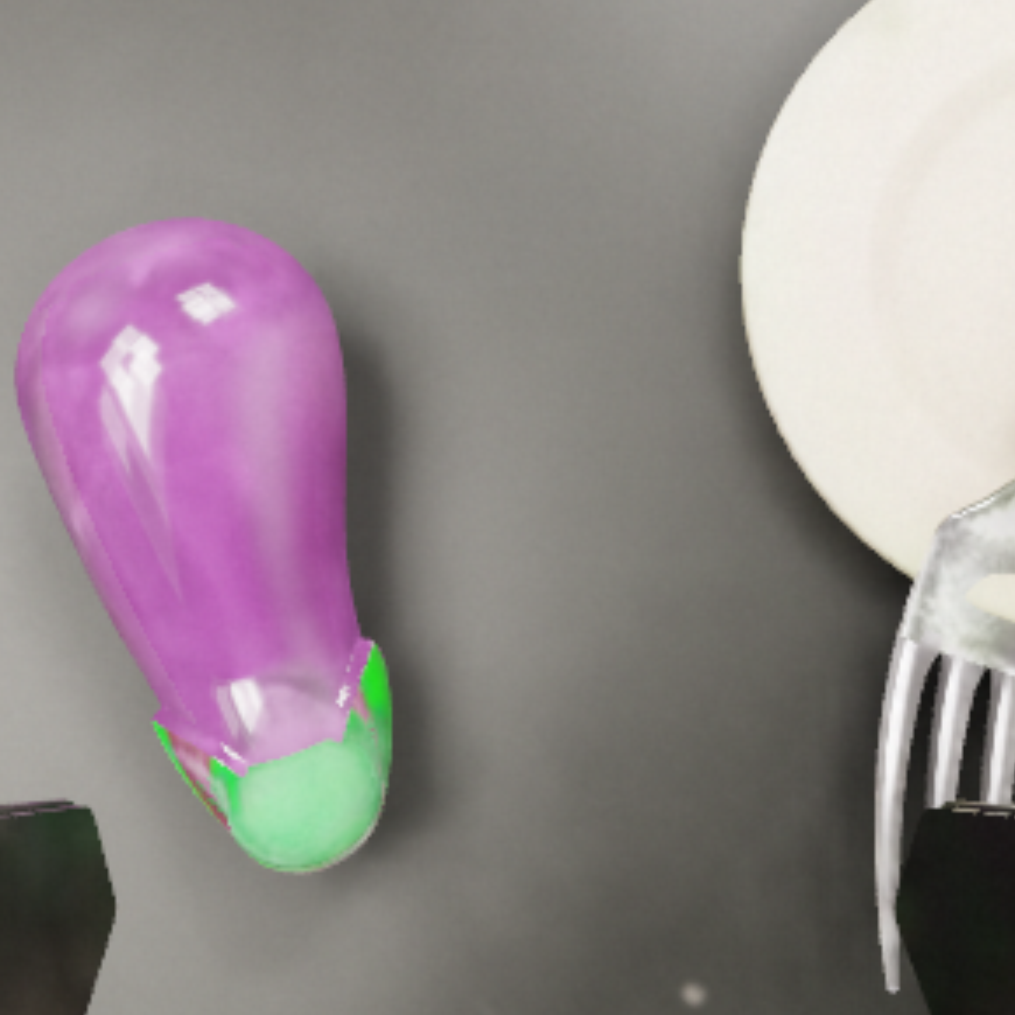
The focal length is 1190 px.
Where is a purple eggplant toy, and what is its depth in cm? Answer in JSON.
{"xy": [159, 484], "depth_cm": 13.0}
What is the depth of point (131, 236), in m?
0.14
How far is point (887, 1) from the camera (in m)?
0.16
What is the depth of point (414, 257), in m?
0.17
